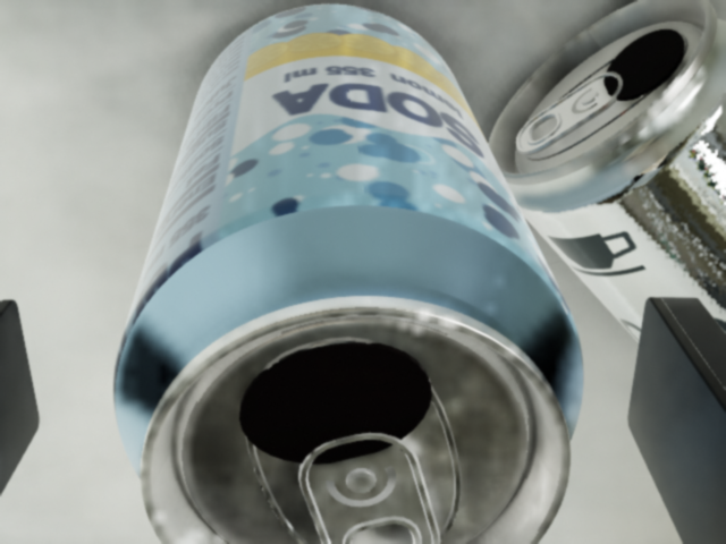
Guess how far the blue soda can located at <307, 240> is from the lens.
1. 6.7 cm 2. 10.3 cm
2
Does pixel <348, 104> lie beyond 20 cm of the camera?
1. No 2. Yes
1
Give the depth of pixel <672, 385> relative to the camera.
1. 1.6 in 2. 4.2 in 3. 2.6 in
2
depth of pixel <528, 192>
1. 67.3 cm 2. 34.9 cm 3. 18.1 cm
3
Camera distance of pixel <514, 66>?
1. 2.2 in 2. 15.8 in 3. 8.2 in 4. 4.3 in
3
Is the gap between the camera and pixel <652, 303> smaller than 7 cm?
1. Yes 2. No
2
